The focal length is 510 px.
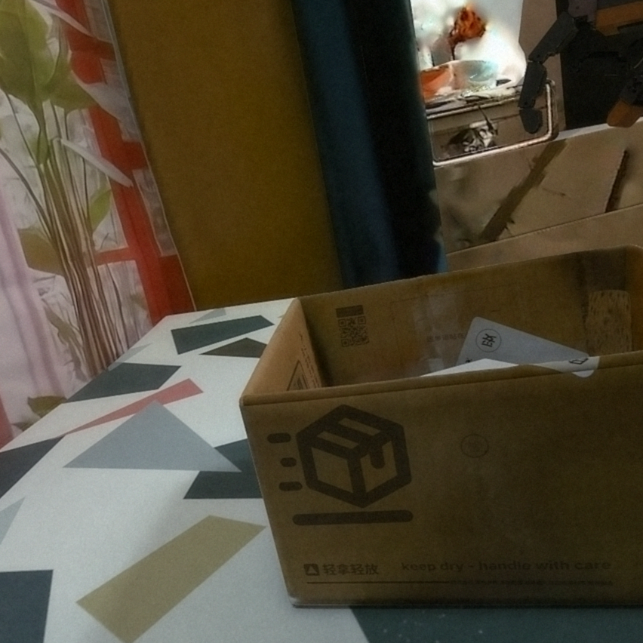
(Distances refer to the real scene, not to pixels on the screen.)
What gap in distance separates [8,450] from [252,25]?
77.3 cm

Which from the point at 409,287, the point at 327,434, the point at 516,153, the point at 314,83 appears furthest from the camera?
the point at 516,153

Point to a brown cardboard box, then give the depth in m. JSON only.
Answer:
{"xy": [542, 452], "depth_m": 0.193}

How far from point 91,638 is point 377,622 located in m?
0.129

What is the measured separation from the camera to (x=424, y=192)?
1022 millimetres

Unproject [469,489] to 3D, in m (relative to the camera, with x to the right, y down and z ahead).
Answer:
(0.054, 0.062, 0.201)

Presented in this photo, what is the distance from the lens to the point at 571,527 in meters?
0.201

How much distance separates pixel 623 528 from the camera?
19.9 cm

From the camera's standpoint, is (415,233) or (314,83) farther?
(415,233)

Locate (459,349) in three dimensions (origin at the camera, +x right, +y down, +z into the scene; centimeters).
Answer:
(8.4, 1.6, 33.3)

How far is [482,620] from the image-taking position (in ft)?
0.697

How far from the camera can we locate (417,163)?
1.004 meters

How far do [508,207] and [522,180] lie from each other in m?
0.066

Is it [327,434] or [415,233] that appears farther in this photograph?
[415,233]

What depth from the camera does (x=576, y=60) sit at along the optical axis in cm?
66.0

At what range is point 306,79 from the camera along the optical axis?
90.8 centimetres

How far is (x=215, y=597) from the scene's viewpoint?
0.243 metres

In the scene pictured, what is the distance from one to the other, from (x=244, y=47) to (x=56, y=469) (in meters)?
0.762
